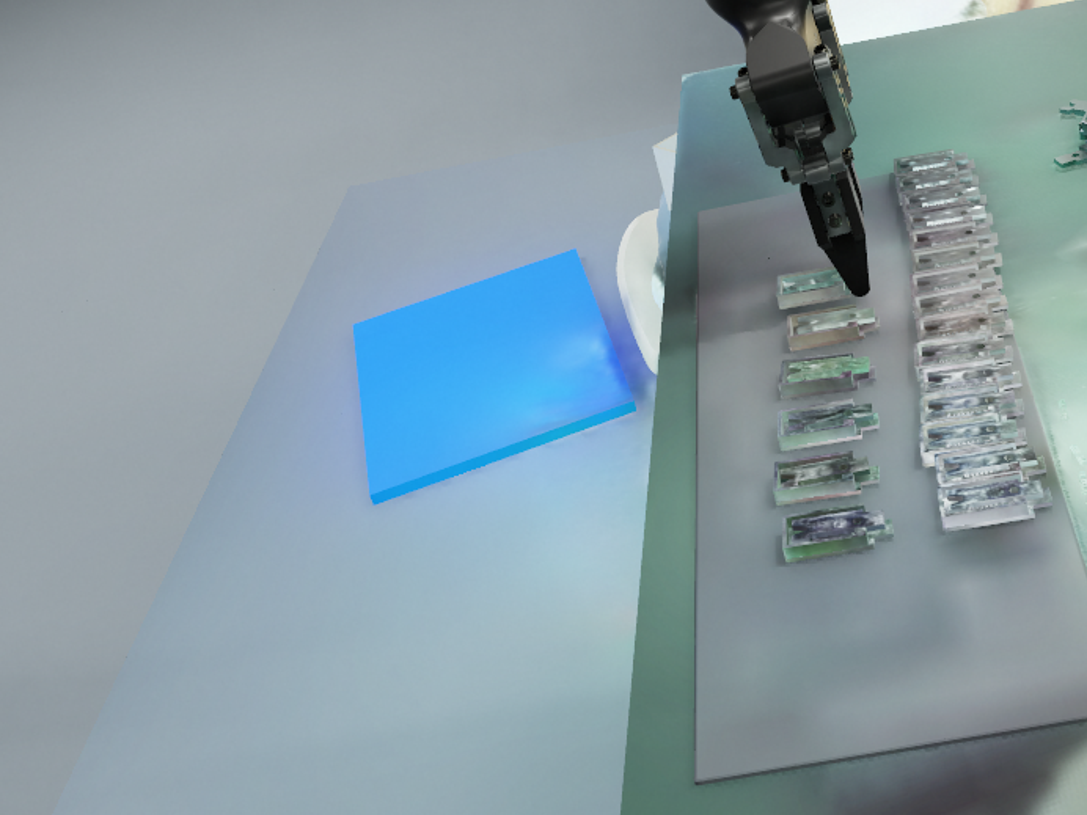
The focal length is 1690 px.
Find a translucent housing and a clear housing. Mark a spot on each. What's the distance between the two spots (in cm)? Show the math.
Translucent housing: at (823, 492), depth ≈ 60.3 cm
Clear housing: at (991, 456), depth ≈ 59.5 cm
Gap across the image ≈ 6.0 cm
Depth gap = 60.3 - 59.5 = 0.8 cm
Distance = √(gap across the image² + depth gap²) = √(6.0² + 0.8²) = 6.1 cm
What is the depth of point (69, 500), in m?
2.144
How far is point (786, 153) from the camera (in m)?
0.658
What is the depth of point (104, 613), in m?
1.914
